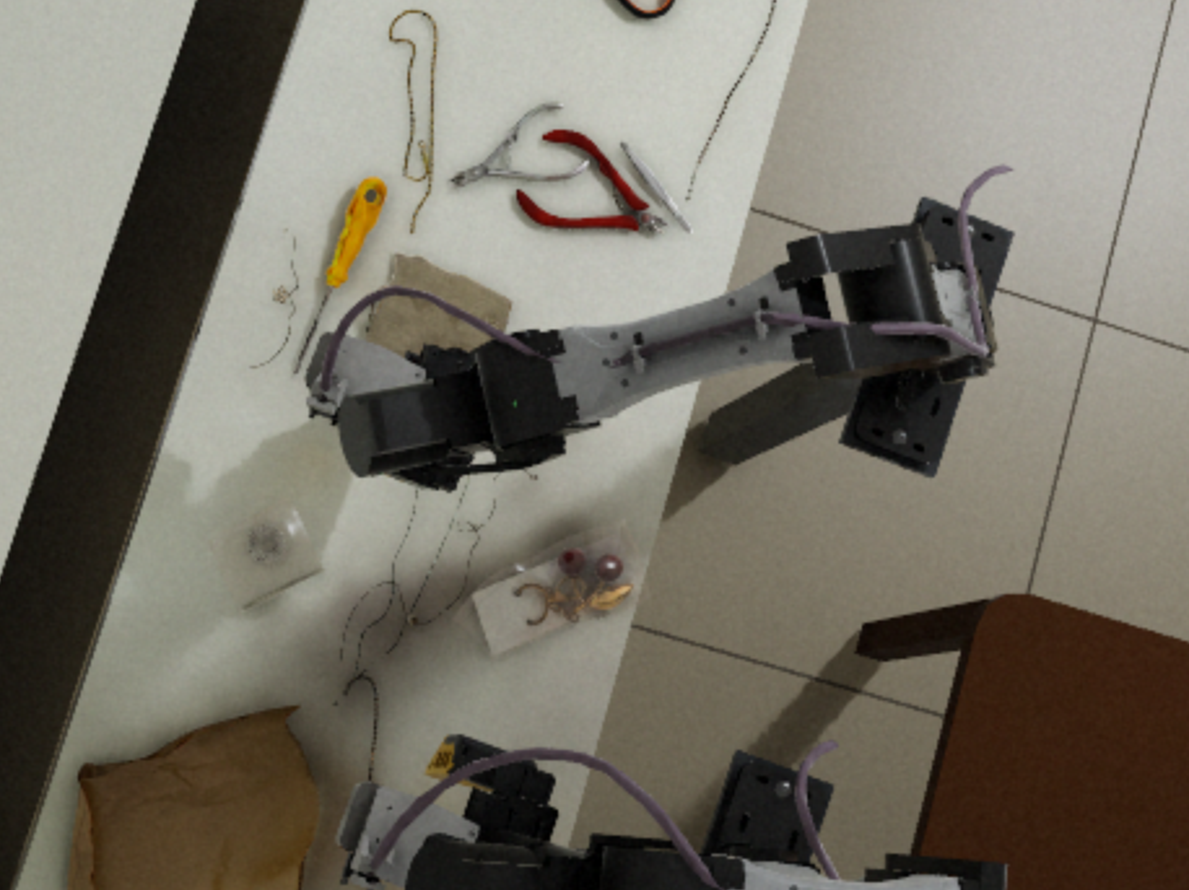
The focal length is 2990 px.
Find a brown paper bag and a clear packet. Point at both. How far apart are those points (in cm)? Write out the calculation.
Brown paper bag: pixel (193, 813), depth ≈ 212.9 cm
Clear packet: pixel (564, 582), depth ≈ 224.6 cm
Offset in the image plane ≈ 29.1 cm
Depth offset = 224.6 - 212.9 = 11.7 cm
Straight-line distance = √(offset in the image plane² + depth offset²) = √(29.1² + 11.7²) = 31.4 cm
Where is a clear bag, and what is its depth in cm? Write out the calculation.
Pixel: (284, 546)
Edges: (223, 575), (305, 534)
Size in pixels = √((305 - 223)² + (575 - 534)²) = 92 px
True size ≈ 6.6 cm
Distance = focal length × true size / size in pixels = 2990 × 6.6 / 92 = 214.5 cm
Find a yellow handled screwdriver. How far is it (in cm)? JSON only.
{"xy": [364, 219], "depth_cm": 226.2}
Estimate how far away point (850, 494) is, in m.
3.108
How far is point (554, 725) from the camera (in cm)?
224.5
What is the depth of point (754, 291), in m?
1.937
